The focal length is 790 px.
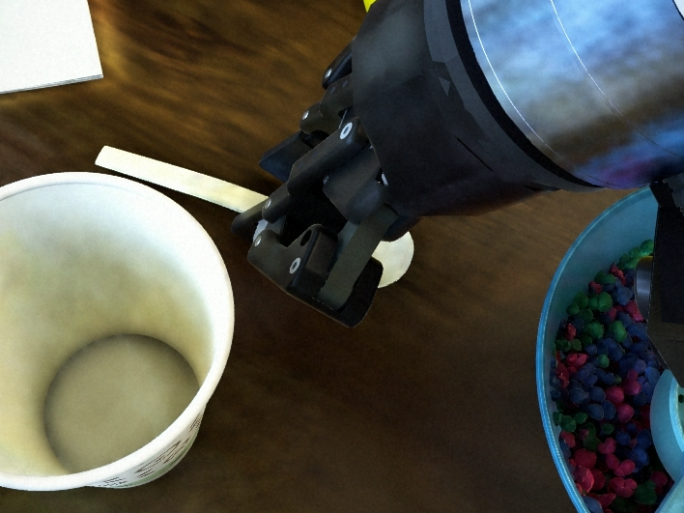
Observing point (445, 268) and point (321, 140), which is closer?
point (321, 140)

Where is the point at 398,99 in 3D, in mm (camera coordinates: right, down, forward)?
(15, -41, 204)

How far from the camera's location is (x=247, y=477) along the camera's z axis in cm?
30.5

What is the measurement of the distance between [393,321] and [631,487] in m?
0.11

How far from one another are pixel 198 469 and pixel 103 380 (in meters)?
0.05

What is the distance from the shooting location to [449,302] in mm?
343

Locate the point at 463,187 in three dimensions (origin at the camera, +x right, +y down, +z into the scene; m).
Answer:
(0.033, -0.018, 0.212)

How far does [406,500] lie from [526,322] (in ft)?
0.30

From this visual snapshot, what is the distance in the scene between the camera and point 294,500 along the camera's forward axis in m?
0.30

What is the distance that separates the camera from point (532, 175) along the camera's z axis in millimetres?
192

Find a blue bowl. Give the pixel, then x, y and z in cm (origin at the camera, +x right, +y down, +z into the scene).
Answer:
[572, 274], at (8.5, 0.7, 29.2)

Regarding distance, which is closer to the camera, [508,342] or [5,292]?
[5,292]

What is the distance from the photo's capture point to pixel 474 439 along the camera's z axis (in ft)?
1.05

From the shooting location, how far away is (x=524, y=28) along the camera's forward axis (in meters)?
0.16

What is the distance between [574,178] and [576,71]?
0.04 m

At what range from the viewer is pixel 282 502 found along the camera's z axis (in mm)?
303

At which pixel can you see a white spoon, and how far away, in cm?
[213, 187], 34.0 cm

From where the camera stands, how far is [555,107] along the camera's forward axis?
16.5cm

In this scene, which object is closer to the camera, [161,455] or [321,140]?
[161,455]
